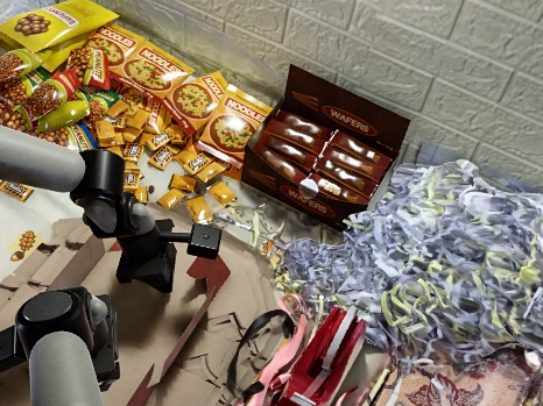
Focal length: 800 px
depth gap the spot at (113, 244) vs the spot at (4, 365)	0.31 meters
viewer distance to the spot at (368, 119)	1.27 meters
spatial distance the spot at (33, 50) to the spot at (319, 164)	0.51 meters
